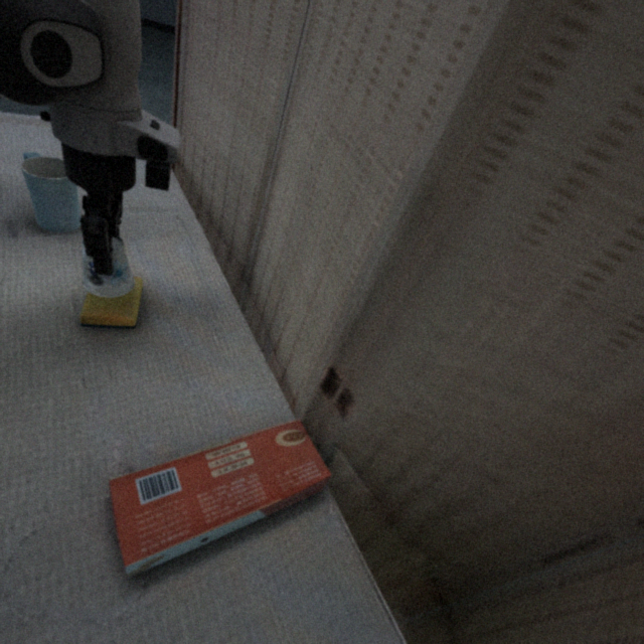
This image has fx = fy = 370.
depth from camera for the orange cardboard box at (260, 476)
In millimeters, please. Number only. 427
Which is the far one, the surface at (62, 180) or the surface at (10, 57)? surface at (62, 180)
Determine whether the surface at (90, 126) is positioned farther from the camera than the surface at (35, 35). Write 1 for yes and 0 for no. 1
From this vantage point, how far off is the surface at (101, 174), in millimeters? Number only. 418
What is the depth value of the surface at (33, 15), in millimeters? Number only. 267
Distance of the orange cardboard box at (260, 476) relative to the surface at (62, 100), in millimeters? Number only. 421
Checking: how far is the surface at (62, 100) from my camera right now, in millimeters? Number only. 326
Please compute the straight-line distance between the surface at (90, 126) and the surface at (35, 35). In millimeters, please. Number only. 106
